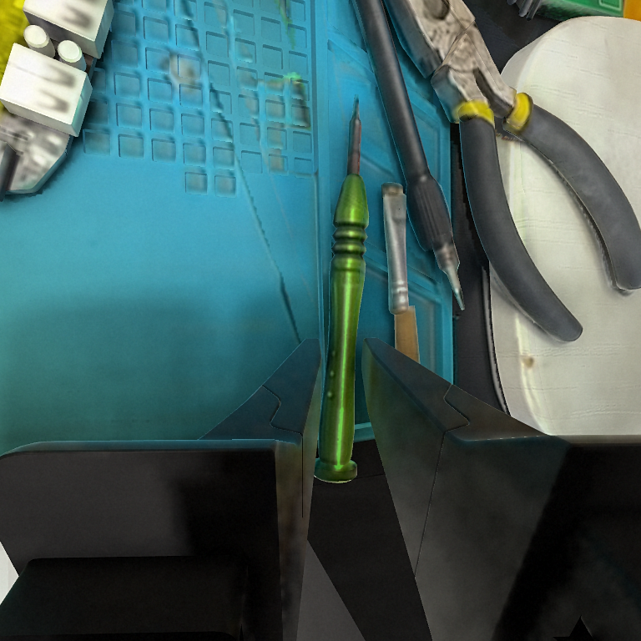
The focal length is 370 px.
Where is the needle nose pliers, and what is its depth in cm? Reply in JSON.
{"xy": [455, 62], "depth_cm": 11.3}
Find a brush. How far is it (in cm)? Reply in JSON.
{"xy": [392, 220], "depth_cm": 11.7}
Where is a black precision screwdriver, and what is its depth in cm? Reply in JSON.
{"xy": [411, 153], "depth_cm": 11.8}
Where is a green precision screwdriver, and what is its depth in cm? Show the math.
Location: (330, 454)
Edges: (334, 482), (361, 128)
Size in pixels = sqrt((361 - 334)^2 + (482 - 128)^2) = 355 px
Actual size ≈ 10.5 cm
Depth = focal length * actual size / size in pixels = 370 * 10.5 / 355 = 10.9 cm
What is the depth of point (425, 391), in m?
0.072
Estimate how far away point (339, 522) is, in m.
0.248
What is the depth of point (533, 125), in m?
0.121
